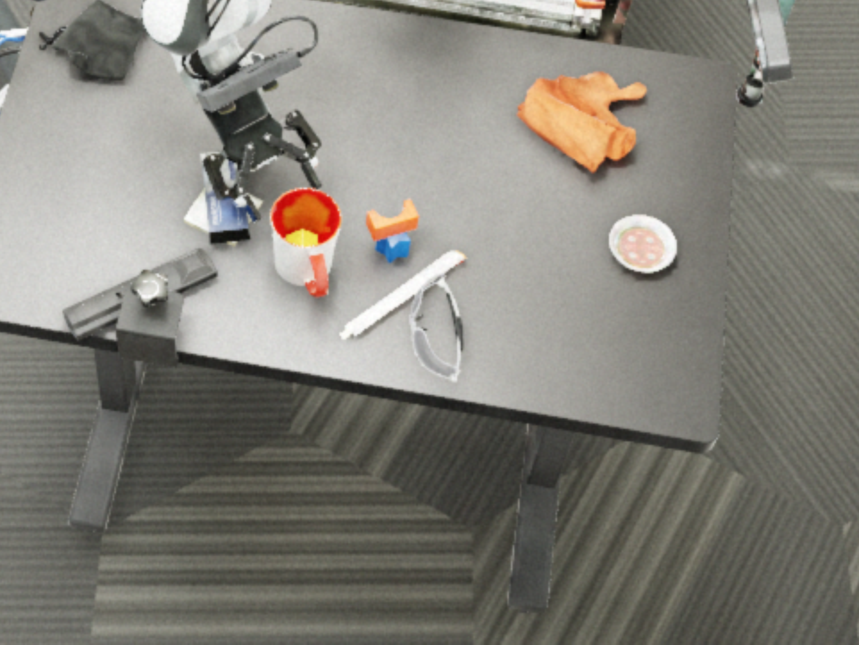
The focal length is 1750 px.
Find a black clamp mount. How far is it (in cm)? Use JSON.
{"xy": [145, 335], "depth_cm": 218.0}
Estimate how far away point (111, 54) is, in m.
2.446
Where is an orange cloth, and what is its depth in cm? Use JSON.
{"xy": [595, 129], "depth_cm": 235.7}
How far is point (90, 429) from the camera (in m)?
3.091
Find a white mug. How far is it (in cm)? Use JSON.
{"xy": [311, 272], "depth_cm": 223.3}
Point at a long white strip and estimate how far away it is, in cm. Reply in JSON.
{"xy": [358, 327], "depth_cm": 222.4}
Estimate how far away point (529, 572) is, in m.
2.864
